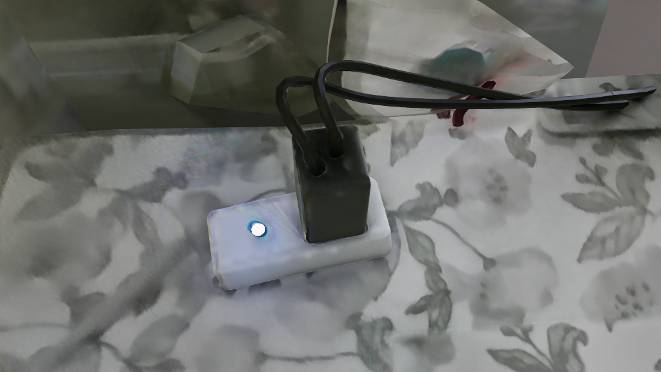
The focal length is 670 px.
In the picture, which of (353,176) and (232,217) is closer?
(353,176)

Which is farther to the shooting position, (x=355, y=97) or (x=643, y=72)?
(x=643, y=72)

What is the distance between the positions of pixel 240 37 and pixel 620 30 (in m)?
1.23

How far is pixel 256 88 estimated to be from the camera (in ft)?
1.98

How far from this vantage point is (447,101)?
0.45 metres

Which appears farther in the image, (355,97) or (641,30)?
(641,30)

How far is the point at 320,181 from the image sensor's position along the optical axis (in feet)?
1.25

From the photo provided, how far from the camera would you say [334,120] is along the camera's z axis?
37.3 centimetres

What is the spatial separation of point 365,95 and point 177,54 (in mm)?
252

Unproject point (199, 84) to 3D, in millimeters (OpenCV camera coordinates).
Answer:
(-117, -90, 600)

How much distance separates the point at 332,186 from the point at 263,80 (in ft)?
0.80

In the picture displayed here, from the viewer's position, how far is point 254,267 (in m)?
0.43

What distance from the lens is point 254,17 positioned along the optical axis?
577 mm

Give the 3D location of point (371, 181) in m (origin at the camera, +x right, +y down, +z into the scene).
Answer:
(0.028, -0.003, 0.453)

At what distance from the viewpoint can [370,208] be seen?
17.37 inches

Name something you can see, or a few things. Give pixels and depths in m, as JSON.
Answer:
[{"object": "black cord", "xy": [535, 101], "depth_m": 0.463}]

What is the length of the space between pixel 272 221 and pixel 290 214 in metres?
0.01

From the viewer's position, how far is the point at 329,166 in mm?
385
